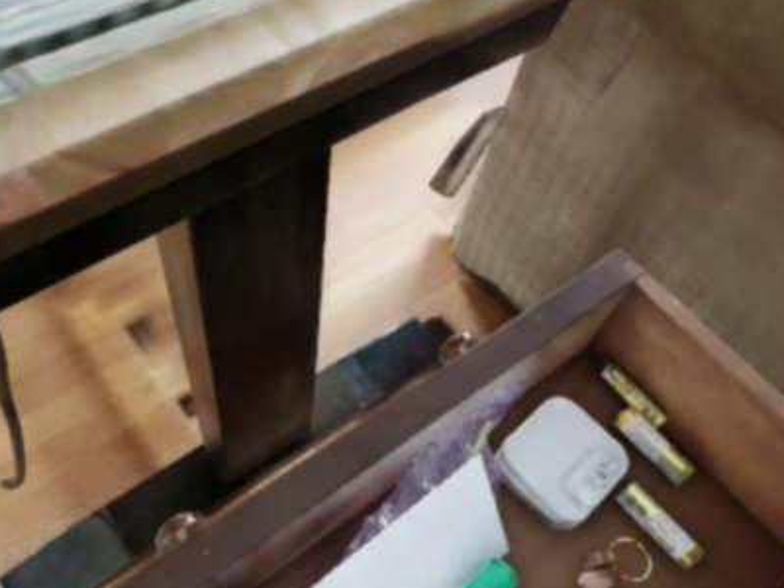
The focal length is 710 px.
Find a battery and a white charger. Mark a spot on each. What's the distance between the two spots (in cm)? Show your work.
Battery: pixel (661, 532), depth ≈ 38.1 cm
White charger: pixel (567, 471), depth ≈ 38.9 cm
Difference in the image plane ≈ 5.7 cm
Depth difference = 38.9 − 38.1 = 0.8 cm
Distance = √(difference in the image plane² + depth difference²) = √(5.7² + 0.8²) = 5.8 cm
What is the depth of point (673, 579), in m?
0.381
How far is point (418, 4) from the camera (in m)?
0.360
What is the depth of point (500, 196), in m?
0.952
